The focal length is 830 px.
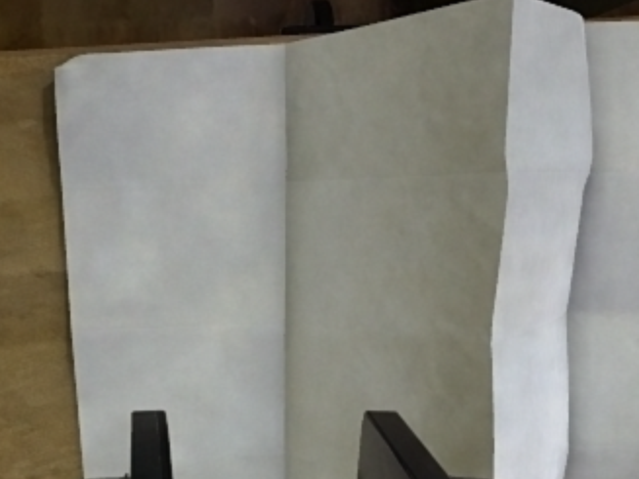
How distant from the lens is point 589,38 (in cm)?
29.0

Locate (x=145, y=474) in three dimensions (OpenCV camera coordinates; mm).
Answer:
(-29, 40, 135)

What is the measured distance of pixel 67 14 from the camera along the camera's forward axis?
1.129m

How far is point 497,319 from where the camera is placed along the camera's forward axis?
0.773 ft

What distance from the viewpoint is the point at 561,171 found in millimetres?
262

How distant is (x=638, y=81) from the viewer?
0.291 meters

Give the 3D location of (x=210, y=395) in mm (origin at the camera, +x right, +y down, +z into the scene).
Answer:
(-36, 51, 269)

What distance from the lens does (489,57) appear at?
232mm

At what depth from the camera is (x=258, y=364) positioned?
0.890 feet

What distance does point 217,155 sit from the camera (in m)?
0.265

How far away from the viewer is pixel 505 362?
0.786 feet

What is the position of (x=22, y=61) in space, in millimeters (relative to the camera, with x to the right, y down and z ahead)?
(-92, -55, 254)
